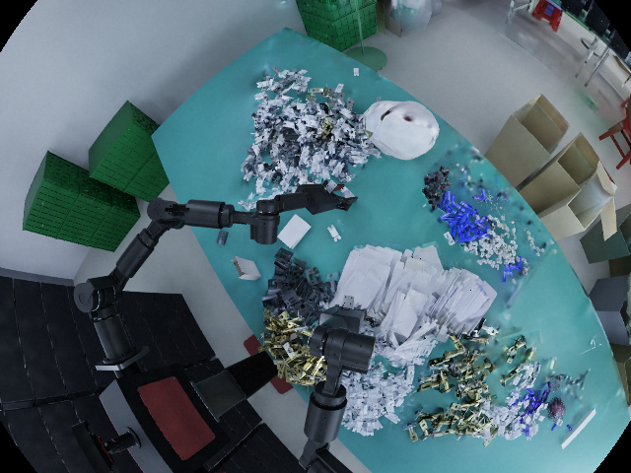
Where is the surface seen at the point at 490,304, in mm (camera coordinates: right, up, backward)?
(603, -236, -699)

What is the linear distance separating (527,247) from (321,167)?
0.892 metres

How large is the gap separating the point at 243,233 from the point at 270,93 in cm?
75.3

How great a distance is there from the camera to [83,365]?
70.5 cm

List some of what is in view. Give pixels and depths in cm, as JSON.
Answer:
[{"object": "white plastic bag", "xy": [414, 123], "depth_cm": 75.2}]

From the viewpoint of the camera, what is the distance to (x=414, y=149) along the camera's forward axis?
78.7 cm

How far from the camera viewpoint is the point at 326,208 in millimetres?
731

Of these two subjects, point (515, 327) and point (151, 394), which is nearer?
point (151, 394)

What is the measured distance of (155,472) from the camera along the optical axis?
13.92 inches

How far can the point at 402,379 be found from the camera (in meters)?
0.736

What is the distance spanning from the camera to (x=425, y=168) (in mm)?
894

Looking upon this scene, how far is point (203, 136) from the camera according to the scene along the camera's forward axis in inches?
47.27

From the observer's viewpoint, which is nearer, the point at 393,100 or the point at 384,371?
the point at 384,371

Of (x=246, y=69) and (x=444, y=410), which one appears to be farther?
(x=246, y=69)

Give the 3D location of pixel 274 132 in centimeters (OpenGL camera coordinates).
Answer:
(-17.5, 44.4, -100.3)

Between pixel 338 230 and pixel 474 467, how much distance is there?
1199 millimetres

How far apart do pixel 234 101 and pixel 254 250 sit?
0.857 metres

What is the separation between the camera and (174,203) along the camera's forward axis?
59.6 centimetres
